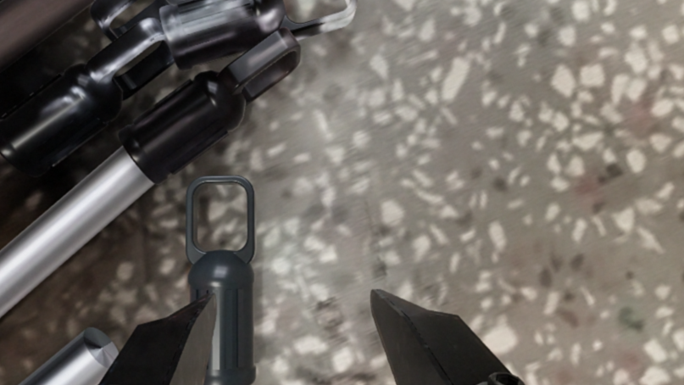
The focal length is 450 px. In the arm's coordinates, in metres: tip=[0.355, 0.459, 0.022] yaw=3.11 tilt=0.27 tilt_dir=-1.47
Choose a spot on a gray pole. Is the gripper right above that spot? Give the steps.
Gray pole: at (125, 177)
Spot straight below the gripper: (293, 280)
Gap right in the picture ≈ -0.067 m
Gap up in the picture ≈ 0.044 m
Picture right, in the arm's axes = (cos(yaw), sin(yaw)) = (cos(3.11), sin(3.11)) = (-1.000, 0.032)
Picture up, in the arm's axes = (-sin(yaw), cos(yaw)) = (-0.032, -1.000)
Move = gap right × picture right + gap up × picture up = -0.067 × (-1.000, 0.032) + 0.044 × (-0.032, -1.000) = (0.066, -0.046) m
Goal = tip + move = (0.355, 0.459) + (0.066, -0.046) = (0.421, 0.413) m
Distance to move = √(0.066² + (-0.046)²) = 0.080 m
Lined up (within 0.02 m)? 0.080 ≥ 0.02, so no
